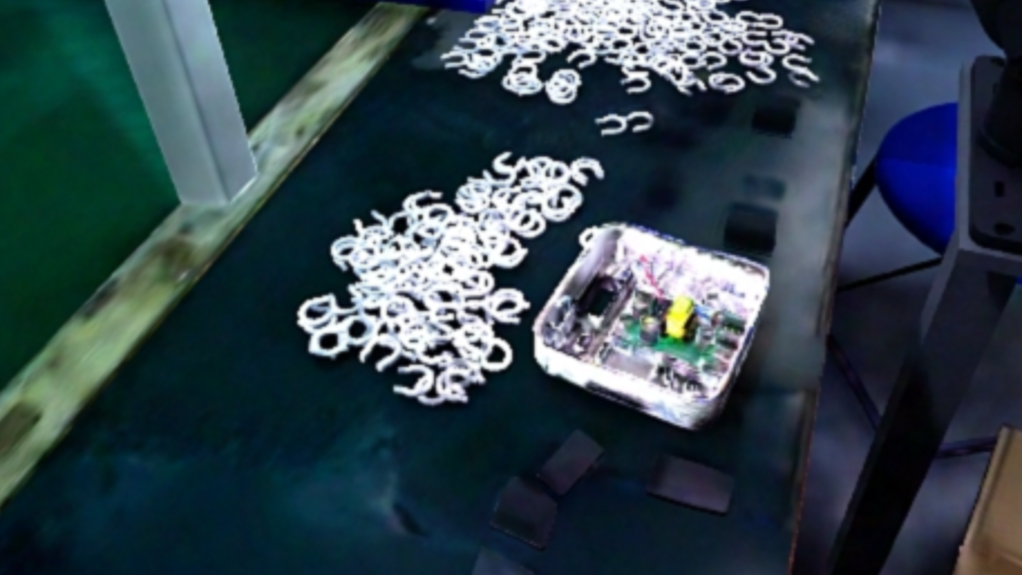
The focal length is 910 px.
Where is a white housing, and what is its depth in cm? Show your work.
Pixel: (680, 287)
Endpoints: (561, 283), (745, 355)
Size in the image = √((745 − 561)² + (355 − 283)²) = 198 px
Actual size ≈ 10.2 cm
Distance = focal length × actual size ÷ size in the image = 910 × 10.2 ÷ 198 = 46.9 cm
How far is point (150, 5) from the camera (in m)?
0.479
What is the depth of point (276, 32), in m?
0.736
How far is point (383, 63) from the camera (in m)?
0.695
